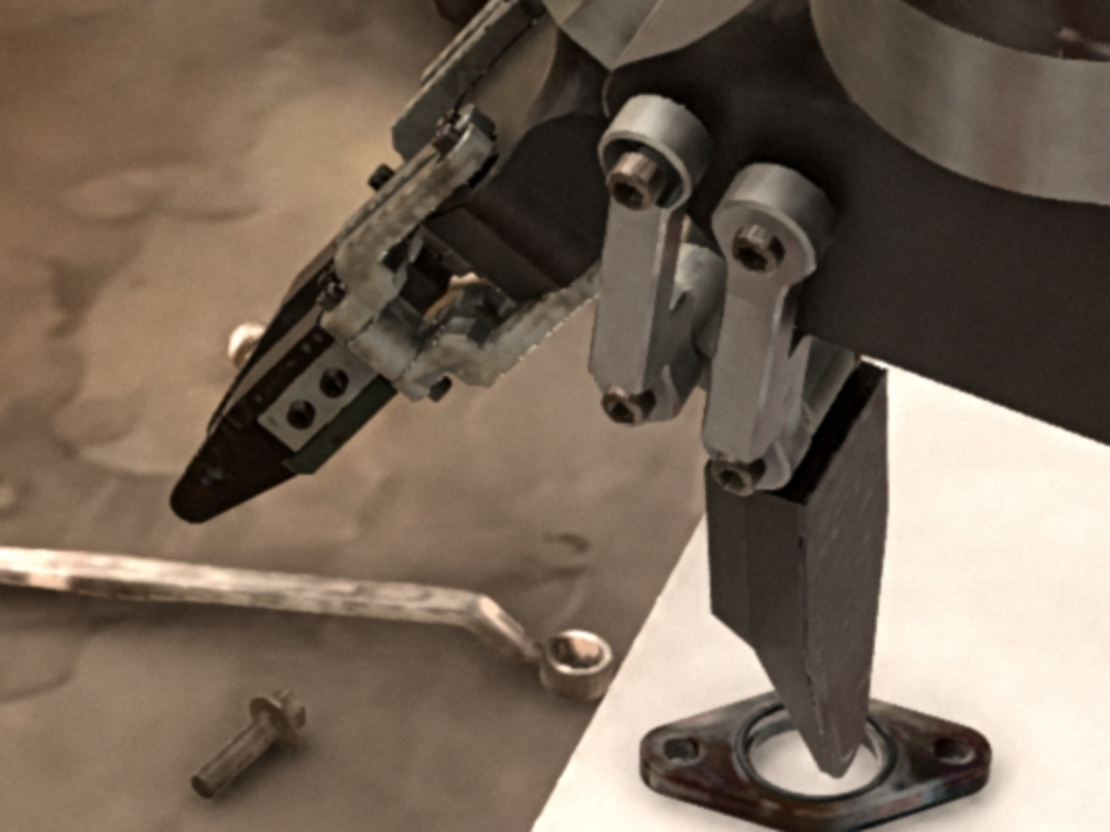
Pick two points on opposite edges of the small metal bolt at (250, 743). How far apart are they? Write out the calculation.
True size: about 2.7 cm
Edges: (200, 794), (296, 698)
Apparent size = sqrt((296 - 200)^2 + (794 - 698)^2) = 136 px
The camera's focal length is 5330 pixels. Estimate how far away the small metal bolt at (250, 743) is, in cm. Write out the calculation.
Depth = focal length * true size / apparent size = 5330 * 2.7 / 136 = 105.8 cm
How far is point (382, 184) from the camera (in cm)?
99.9
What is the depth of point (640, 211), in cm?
51.4
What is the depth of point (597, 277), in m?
0.931
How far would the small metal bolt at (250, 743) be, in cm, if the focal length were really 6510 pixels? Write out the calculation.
Depth = focal length * true size / apparent size = 6510 * 2.7 / 136 = 129.2 cm
